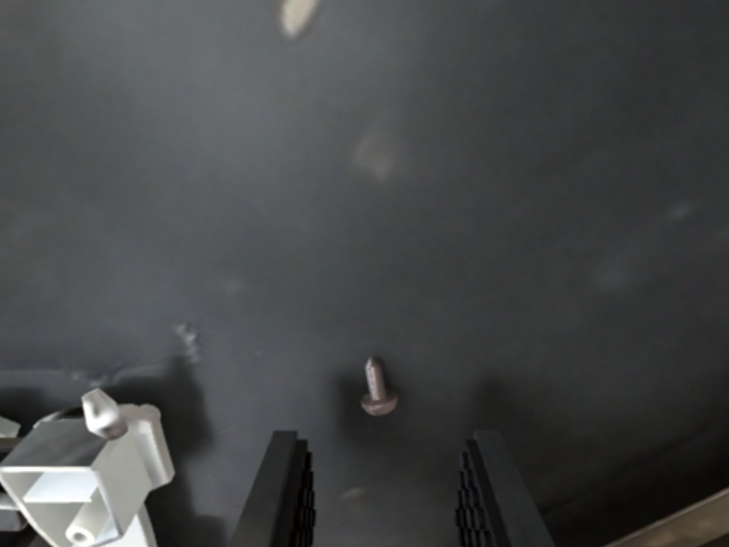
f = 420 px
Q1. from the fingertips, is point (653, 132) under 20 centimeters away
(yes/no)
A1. yes

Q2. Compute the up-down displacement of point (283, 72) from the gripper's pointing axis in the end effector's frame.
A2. Offset is 7.4 centimeters up.

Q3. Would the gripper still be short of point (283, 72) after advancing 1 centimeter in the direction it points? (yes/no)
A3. yes

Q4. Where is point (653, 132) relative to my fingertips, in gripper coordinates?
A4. It's 5.3 centimeters right, 6.3 centimeters up and 2.6 centimeters forward in the gripper's frame.

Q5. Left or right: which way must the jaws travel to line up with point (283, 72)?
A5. Going by the photo, left.

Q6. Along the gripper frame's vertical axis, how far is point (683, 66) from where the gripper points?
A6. Jog 7.5 centimeters up.

